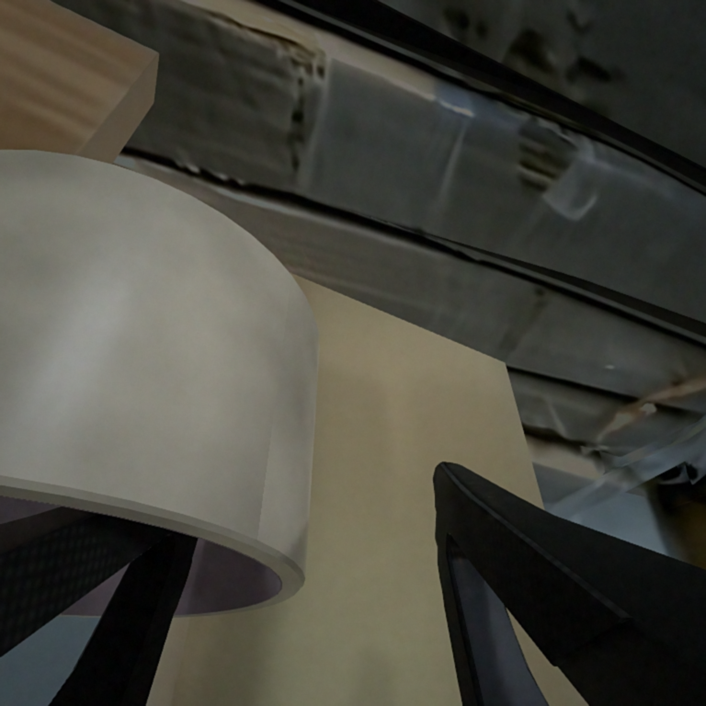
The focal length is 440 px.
Prompt: Quick one: depth of pixel (461, 602)? Roughly is fine.
Response: 7 cm

Prompt: Guess how far pixel (246, 591) is from the lens. Roughly is fine.
Response: 9 cm

Prompt: How much farther away does pixel (386, 490) sit than pixel (81, 563)? Roughly is fine.
Response: 8 cm

Prompt: Let me know the depth of pixel (322, 51). Roughly is fine.
Response: 38 cm

Prompt: What's the distance from my viewpoint to pixel (248, 349)? Roughly is fine.
Response: 6 cm

Prompt: What depth does the camera see pixel (27, 618) at? Roughly is fine.
Response: 4 cm

